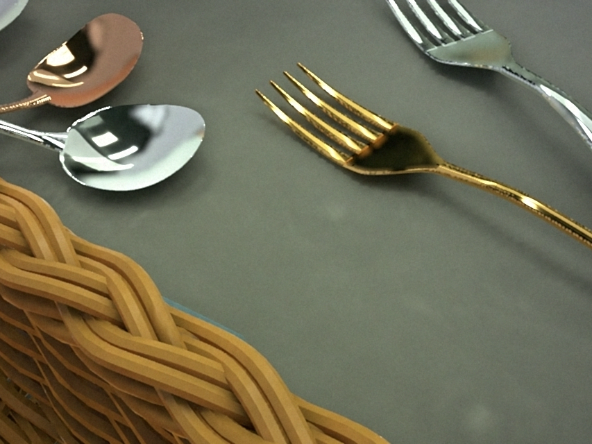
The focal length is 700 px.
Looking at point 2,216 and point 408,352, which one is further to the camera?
point 408,352

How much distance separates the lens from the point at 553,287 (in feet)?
0.55

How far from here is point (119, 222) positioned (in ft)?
0.64

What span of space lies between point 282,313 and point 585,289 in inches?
2.83

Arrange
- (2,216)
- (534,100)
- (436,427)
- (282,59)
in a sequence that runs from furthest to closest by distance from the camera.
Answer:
(282,59), (534,100), (436,427), (2,216)

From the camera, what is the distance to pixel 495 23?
0.24 meters

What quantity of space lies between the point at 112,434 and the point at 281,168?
101 mm

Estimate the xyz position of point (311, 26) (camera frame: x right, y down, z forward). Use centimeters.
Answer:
(0.6, -7.0, 25.4)

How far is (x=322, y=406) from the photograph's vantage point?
153 millimetres

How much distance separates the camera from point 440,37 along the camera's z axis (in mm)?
237

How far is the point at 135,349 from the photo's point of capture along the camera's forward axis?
94 mm

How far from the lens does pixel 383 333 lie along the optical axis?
164 millimetres

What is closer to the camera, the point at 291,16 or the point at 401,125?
the point at 401,125

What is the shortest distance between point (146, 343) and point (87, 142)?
0.13 metres

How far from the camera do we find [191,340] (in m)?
0.10

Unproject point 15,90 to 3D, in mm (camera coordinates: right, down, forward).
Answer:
(-97, -46, 243)

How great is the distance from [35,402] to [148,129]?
9.1 centimetres
